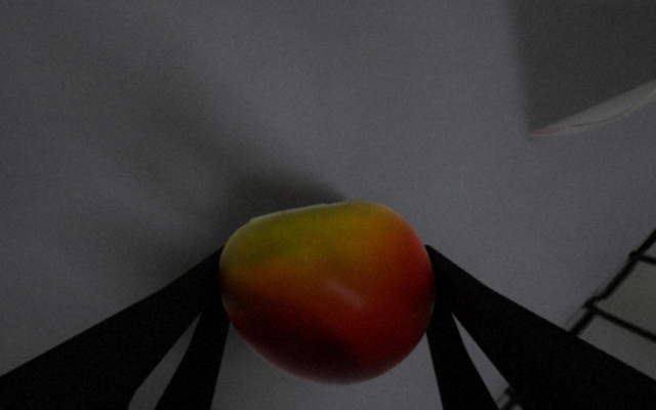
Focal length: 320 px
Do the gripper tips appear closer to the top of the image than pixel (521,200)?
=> No.
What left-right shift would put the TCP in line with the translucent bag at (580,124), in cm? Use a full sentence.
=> Measured left/right from the fingertips, the translucent bag at (580,124) sits 13.3 cm to the right.
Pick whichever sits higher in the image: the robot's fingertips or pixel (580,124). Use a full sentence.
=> Pixel (580,124) is higher in the image.
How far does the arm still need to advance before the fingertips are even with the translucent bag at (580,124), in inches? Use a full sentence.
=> The forward distance from the fingertips along the gripper's axis to the translucent bag at (580,124) is 3.0 in.
